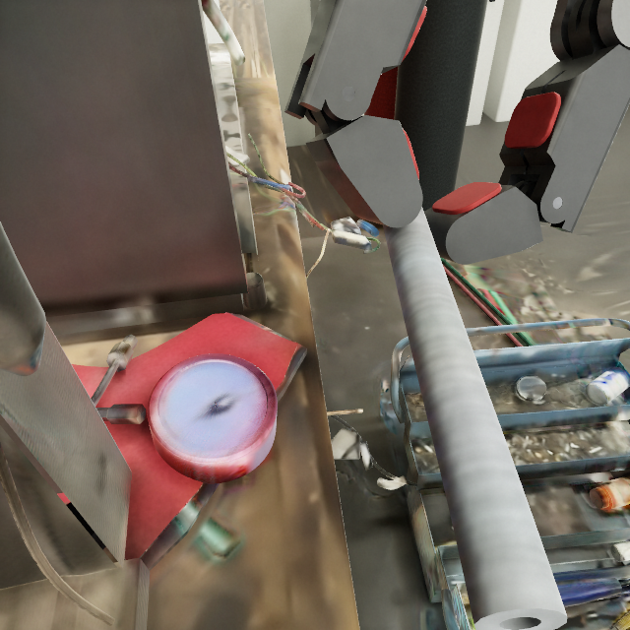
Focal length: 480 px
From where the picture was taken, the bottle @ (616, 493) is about 0.862 meters away.
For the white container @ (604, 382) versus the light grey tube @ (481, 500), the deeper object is the white container.
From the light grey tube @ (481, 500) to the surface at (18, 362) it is 0.126 meters.
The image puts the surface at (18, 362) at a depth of 0.105 meters.
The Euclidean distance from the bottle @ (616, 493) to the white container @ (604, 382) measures 0.210 meters.
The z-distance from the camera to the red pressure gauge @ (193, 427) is 0.258 meters.
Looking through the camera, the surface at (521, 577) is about 0.122 meters away.
